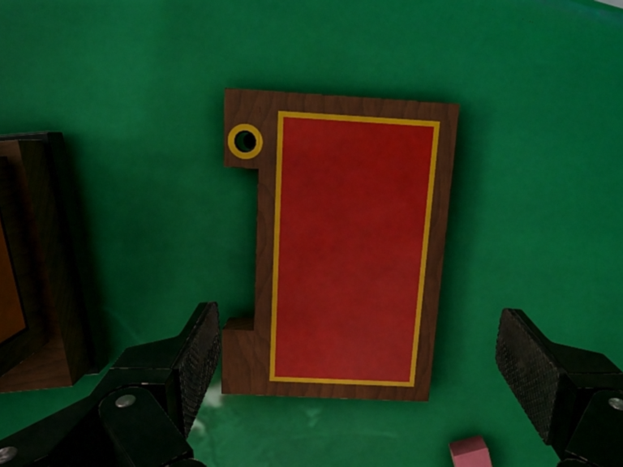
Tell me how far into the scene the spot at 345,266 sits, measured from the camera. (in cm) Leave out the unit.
18.9
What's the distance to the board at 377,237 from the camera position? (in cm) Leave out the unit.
18.6
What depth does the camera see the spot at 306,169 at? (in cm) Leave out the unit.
18.2
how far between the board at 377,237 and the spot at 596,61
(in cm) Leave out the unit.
11.4
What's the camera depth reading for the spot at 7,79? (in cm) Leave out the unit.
19.5
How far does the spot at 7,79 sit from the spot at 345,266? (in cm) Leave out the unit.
15.1
